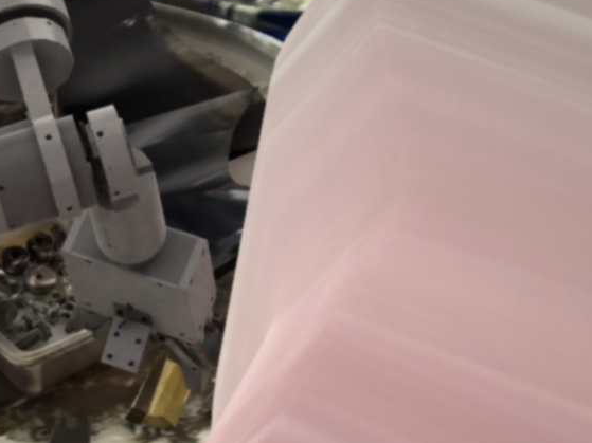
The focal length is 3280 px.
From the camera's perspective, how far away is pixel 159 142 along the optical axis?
2.535m

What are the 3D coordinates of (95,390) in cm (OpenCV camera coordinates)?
(-14.9, 12.6, 243.7)

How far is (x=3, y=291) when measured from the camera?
8.188ft

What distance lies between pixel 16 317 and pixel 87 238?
29.8 cm

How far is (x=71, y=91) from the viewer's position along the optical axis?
2.605 meters

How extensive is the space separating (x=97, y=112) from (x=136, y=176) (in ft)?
0.154

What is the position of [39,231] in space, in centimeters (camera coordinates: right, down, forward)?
(-19.8, 0.7, 253.4)

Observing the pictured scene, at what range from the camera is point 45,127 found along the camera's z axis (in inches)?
80.24

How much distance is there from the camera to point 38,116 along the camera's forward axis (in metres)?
2.055

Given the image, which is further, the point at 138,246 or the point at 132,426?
the point at 132,426

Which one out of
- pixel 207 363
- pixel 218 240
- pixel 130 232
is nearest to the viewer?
pixel 130 232

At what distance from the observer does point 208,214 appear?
8.171 feet

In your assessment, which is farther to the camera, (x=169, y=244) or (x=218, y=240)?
(x=218, y=240)

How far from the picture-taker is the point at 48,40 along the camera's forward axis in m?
2.088

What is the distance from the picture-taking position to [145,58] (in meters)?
2.646

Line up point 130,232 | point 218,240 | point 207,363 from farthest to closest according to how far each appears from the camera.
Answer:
point 218,240
point 207,363
point 130,232

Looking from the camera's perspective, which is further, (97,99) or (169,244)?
(97,99)

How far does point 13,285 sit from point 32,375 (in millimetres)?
107

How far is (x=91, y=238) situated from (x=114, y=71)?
45.4 cm

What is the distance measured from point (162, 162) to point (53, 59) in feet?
1.400

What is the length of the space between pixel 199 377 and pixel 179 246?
18.1 cm

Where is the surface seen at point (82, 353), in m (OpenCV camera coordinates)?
(-0.159, 0.098, 2.434)

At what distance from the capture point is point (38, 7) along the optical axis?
2100mm
